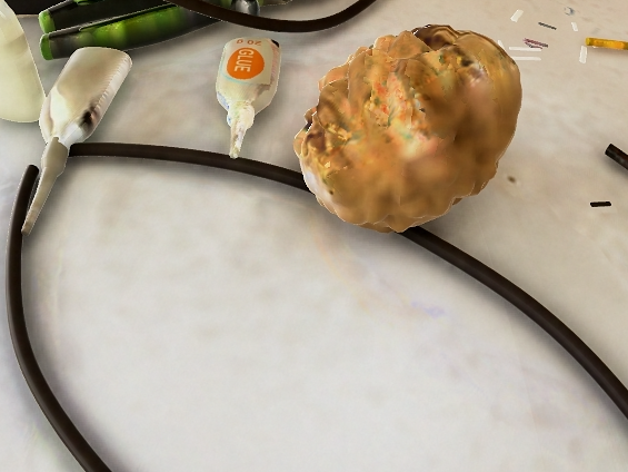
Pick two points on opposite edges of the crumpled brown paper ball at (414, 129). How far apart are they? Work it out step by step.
Real size ≈ 5.8 cm
Opposite edges: (371, 44), (452, 205)
Size in pixels = √((452 - 371)² + (205 - 44)²) = 180 px
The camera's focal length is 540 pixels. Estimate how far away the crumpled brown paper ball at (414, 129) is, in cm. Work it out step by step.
Distance from the camera = focal length · real size / size in pixels = 540 · 5.8 / 180 = 17.4 cm
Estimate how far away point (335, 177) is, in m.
0.17
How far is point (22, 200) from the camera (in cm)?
20.6
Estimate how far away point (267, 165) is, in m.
0.21
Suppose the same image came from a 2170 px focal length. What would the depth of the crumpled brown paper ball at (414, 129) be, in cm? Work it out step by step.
Distance from the camera = focal length · real size / size in pixels = 2170 · 5.8 / 180 = 69.9 cm
